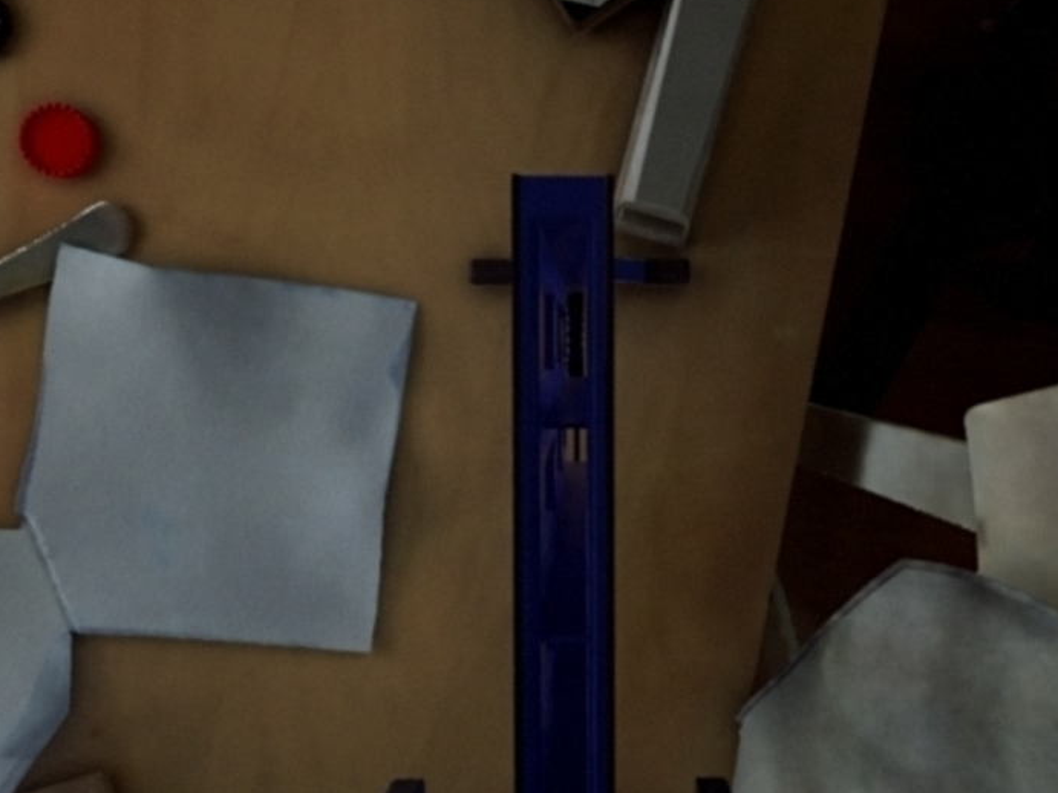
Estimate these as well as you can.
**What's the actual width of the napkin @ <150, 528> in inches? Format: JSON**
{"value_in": 6.3}

